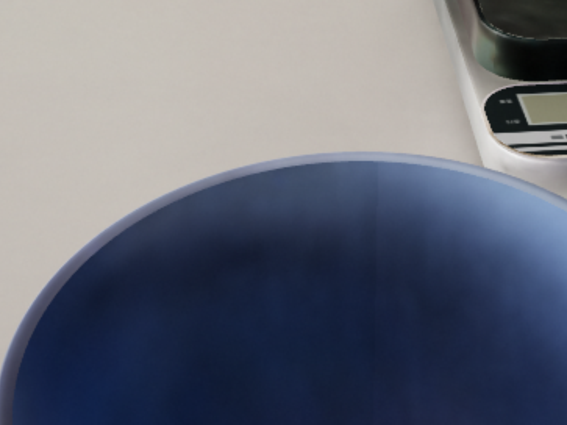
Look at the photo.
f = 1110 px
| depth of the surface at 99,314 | 15.0 centimetres. |
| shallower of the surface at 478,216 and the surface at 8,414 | The surface at 8,414. |
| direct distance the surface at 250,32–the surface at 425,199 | 37.2 centimetres. |
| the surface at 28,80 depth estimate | 49.5 centimetres. |
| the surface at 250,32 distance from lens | 52.2 centimetres. |
